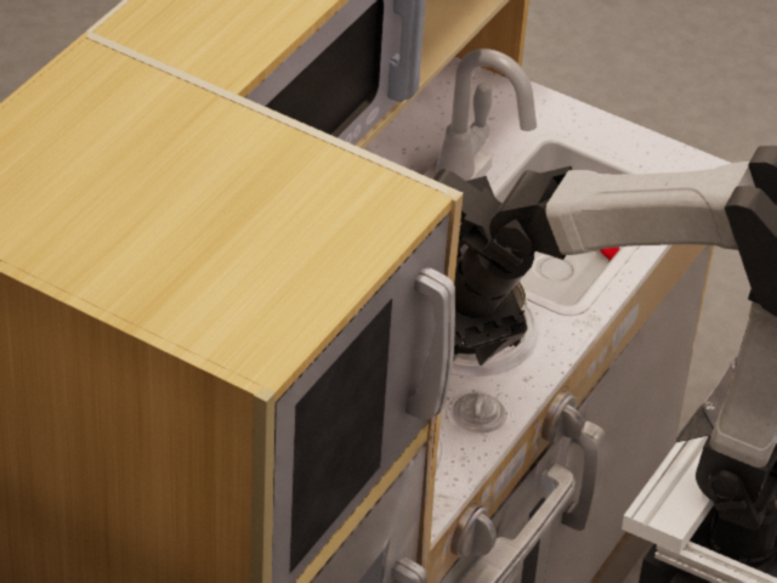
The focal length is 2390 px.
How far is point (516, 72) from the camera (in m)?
2.539
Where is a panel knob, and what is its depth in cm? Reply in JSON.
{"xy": [566, 415], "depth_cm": 248.9}
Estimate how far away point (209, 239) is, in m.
1.935
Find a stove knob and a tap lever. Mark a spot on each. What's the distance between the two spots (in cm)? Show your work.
Stove knob: at (472, 408), depth ≈ 242.1 cm
Tap lever: at (485, 101), depth ≈ 265.8 cm
Gap across the image ≈ 33.1 cm
Depth gap = 265.8 − 242.1 = 23.7 cm
Straight-line distance = √(gap across the image² + depth gap²) = √(33.1² + 23.7²) = 40.7 cm
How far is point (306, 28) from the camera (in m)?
2.144
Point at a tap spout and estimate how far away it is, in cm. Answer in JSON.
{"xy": [528, 119], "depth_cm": 256.7}
